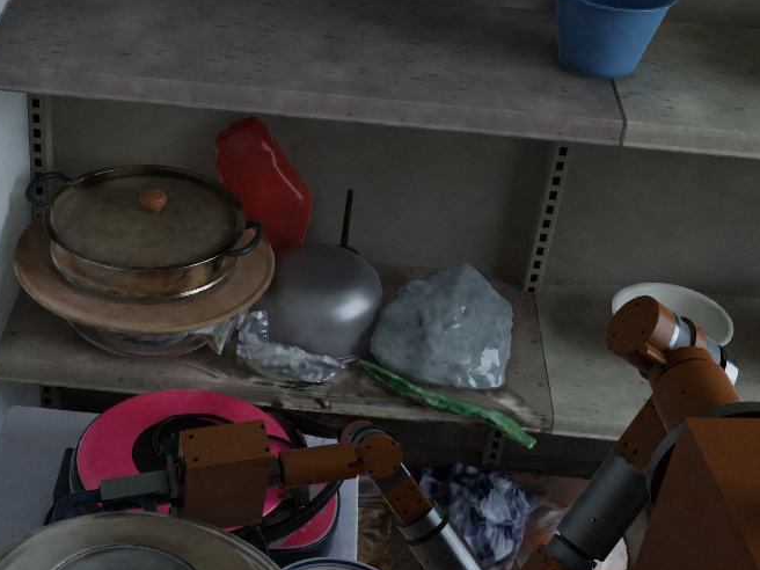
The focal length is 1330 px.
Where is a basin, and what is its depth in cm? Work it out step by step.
Location: (590, 33)
Edges: (556, 20), (661, 20)
Apparent span = 661 - 556 = 105 px
Actual span: about 14.4 cm
Distance from the camera = focal length * actual span / apparent span = 1330 * 14.4 / 105 = 182.4 cm
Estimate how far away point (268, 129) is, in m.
2.245
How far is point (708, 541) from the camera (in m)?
1.188
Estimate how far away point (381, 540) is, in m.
2.313
